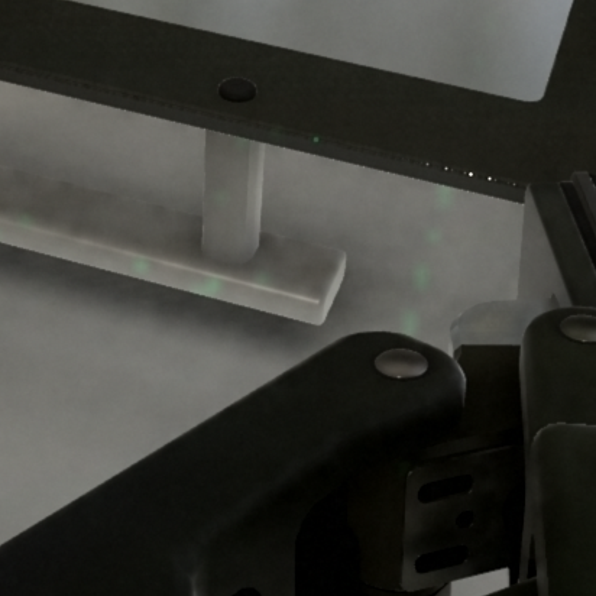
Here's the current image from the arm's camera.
how far away is the surface at <321, 207> from the camera in this shot
Report lengths in cm.
Answer: 28.3 cm
How far into the scene is the surface at <200, 169>, counting from the camera? Report lengths in cm.
Answer: 29.0 cm
The surface at <366, 242> or the surface at <369, 103>: which one is farther away from the camera?
Answer: The surface at <366, 242>
What distance is the surface at <116, 265> from the camera at? Report lengths in cm.
Answer: 25.1 cm
The surface at <194, 534>: less than 7.6 cm from camera? Answer yes or no.
Answer: No
Does the surface at <130, 495> fall at a range of less than 5 cm from the camera? Answer yes or no.
Answer: No
How far apart are the surface at <130, 495> and the surface at <194, 534> in real space, point to point? Report lengths in cm.
Answer: 0.7 cm
